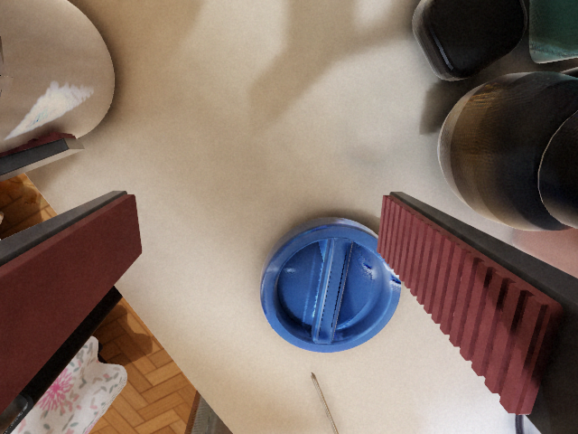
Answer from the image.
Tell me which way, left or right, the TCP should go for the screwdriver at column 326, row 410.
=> Right, no doubt.
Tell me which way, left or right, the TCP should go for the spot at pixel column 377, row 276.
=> Right, no doubt.
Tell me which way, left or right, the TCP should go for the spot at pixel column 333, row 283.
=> Right, no doubt.
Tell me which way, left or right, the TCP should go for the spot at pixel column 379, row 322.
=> Right, no doubt.
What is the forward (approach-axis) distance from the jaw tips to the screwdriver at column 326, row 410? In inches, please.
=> 2.2 in in the pointing direction.
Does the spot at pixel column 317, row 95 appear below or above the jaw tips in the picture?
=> The spot at pixel column 317, row 95 appears above the jaw tips in the picture.
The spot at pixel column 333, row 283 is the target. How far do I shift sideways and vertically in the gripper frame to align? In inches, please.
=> The gripper should go 1.6 in right and 2.3 in down.
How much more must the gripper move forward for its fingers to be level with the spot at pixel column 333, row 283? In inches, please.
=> 1.9 in ahead.
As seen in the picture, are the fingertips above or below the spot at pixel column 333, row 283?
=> In the picture, the fingertips are above the spot at pixel column 333, row 283.
